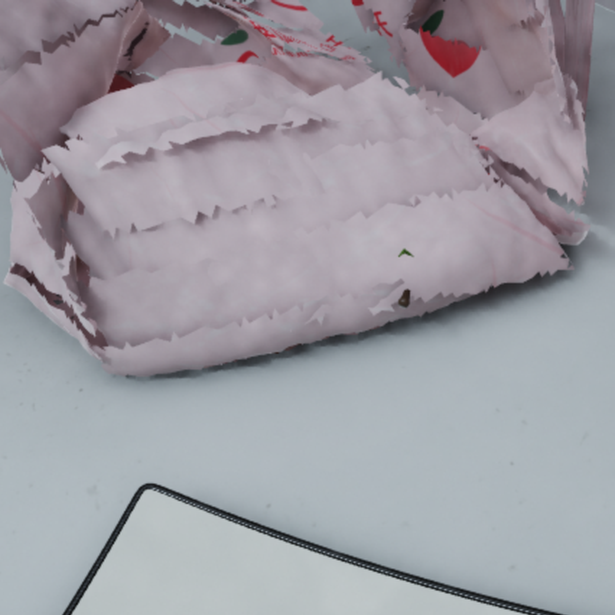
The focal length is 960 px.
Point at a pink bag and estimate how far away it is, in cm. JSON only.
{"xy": [182, 185], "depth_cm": 43.1}
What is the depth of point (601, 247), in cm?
51.8
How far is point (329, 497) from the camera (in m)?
0.41
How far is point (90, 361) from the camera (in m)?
0.49
